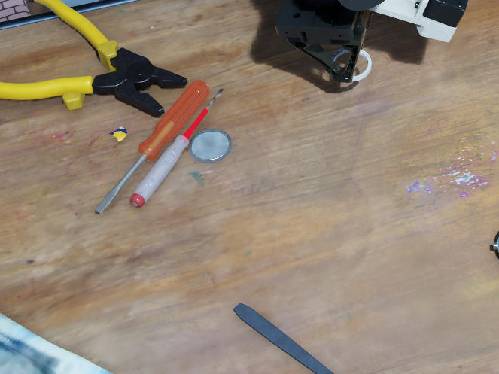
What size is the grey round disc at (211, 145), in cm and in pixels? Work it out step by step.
Real span ≈ 3.7 cm
Opposite edges: (188, 145), (231, 145)
Span in pixels = 231 - 188 = 43 px
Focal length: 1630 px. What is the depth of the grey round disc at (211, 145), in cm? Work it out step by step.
Distance = focal length · real span / span in pixels = 1630 · 3.7 / 43 = 140.3 cm
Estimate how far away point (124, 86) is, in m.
1.446
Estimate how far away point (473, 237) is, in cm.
131.7
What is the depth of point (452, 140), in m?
1.390
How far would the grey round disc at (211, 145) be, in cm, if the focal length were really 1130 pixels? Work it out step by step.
Distance = focal length · real span / span in pixels = 1130 · 3.7 / 43 = 97.2 cm
